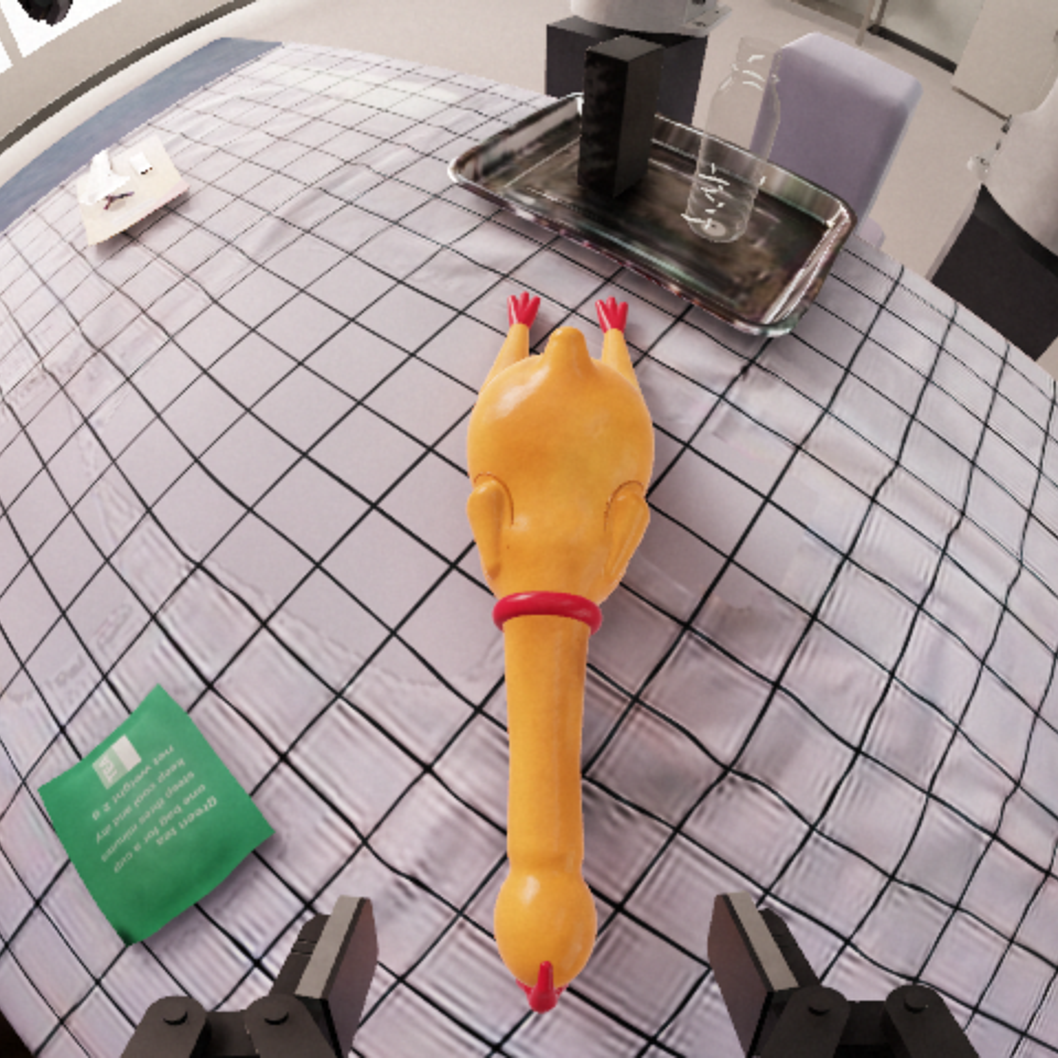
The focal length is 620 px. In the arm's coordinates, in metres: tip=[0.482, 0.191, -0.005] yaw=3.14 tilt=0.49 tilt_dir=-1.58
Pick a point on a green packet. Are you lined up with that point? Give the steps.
Green packet: pixel (144, 805)
Spot straight below the gripper: (539, 891)
Error right in the picture ≈ -0.168 m
Error up in the picture ≈ 0.013 m
Picture right, in the arm's axes = (cos(yaw), sin(yaw)) = (cos(3.14), sin(3.14)) = (-1.000, 0.002)
Picture up, in the arm's axes = (-sin(yaw), cos(yaw)) = (-0.002, -1.000)
Move = error right × picture right + error up × picture up = -0.168 × (-1.000, 0.002) + 0.013 × (-0.002, -1.000) = (0.168, -0.013) m
Goal = tip + move = (0.482, 0.191) + (0.168, -0.013) = (0.650, 0.178) m
Length of the move = √(0.168² + (-0.013)²) = 0.169 m
Lined up (within 0.02 m)? 0.169 ≥ 0.02, so no
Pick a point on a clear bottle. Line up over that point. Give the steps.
Clear bottle: pixel (741, 146)
Spot straight below the gripper: (539, 891)
Error right in the picture ≈ 0.115 m
Error up in the picture ≈ 0.343 m
Picture right, in the arm's axes = (cos(yaw), sin(yaw)) = (cos(3.14), sin(3.14)) = (-1.000, 0.002)
Picture up, in the arm's axes = (-sin(yaw), cos(yaw)) = (-0.002, -1.000)
Move = error right × picture right + error up × picture up = 0.115 × (-1.000, 0.002) + 0.343 × (-0.002, -1.000) = (-0.116, -0.343) m
Goal = tip + move = (0.482, 0.191) + (-0.116, -0.343) = (0.366, -0.152) m
Length of the move = √((-0.116)² + (-0.343)²) = 0.362 m
Lined up already (within 0.02 m)? 0.362 ≥ 0.02, so no
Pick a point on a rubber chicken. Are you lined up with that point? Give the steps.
Rubber chicken: pixel (565, 488)
Spot straight below the gripper: (539, 891)
Error right in the picture ≈ 0.010 m
Error up in the picture ≈ 0.138 m
Picture right, in the arm's axes = (cos(yaw), sin(yaw)) = (cos(3.14), sin(3.14)) = (-1.000, 0.002)
Picture up, in the arm's axes = (-sin(yaw), cos(yaw)) = (-0.002, -1.000)
Move = error right × picture right + error up × picture up = 0.010 × (-1.000, 0.002) + 0.138 × (-0.002, -1.000) = (-0.010, -0.138) m
Goal = tip + move = (0.482, 0.191) + (-0.010, -0.138) = (0.472, 0.053) m
Length of the move = √((-0.010)² + (-0.138)²) = 0.138 m
Lined up (within 0.02 m)? 0.138 ≥ 0.02, so no
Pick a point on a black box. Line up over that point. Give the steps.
Black box: pixel (605, 100)
Spot straight below the gripper: (539, 891)
Error right in the picture ≈ 0.044 m
Error up in the picture ≈ 0.398 m
Picture right, in the arm's axes = (cos(yaw), sin(yaw)) = (cos(3.14), sin(3.14)) = (-1.000, 0.002)
Picture up, in the arm's axes = (-sin(yaw), cos(yaw)) = (-0.002, -1.000)
Move = error right × picture right + error up × picture up = 0.044 × (-1.000, 0.002) + 0.398 × (-0.002, -1.000) = (-0.045, -0.398) m
Goal = tip + move = (0.482, 0.191) + (-0.045, -0.398) = (0.437, -0.207) m
Length of the move = √((-0.045)² + (-0.398)²) = 0.401 m
Lined up already (within 0.02 m)? 0.401 ≥ 0.02, so no
